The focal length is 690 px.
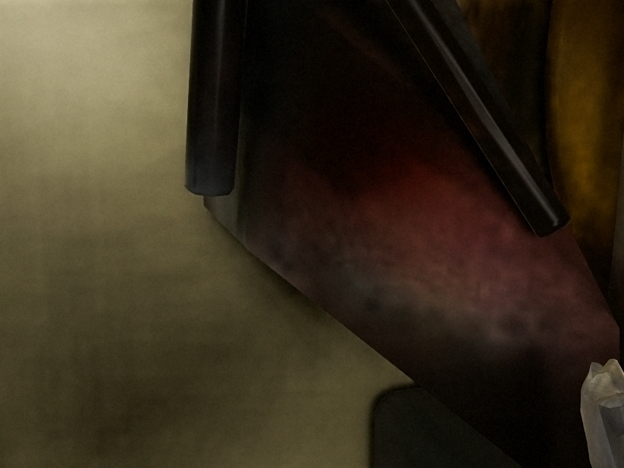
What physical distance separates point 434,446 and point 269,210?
0.10 metres

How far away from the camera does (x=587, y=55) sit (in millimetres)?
137

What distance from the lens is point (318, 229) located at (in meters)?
0.14

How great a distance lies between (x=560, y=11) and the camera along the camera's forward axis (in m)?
0.14

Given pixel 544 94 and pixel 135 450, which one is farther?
pixel 135 450

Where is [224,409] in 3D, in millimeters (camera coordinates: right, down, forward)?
(-30, 59, 231)

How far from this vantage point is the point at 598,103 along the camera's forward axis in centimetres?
14.0

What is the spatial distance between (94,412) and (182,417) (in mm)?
28

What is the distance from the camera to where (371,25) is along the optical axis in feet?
0.43

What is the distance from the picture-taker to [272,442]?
239 mm

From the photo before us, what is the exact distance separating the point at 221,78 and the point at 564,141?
70 mm

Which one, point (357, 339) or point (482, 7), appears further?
point (357, 339)

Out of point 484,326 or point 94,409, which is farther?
point 94,409

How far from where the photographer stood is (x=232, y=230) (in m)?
0.17

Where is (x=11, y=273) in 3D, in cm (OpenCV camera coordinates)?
(-9.0, 1.2, 20.3)

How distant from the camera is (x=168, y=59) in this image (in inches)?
8.09

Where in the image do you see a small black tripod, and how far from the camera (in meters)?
(535, 196), 0.103 meters
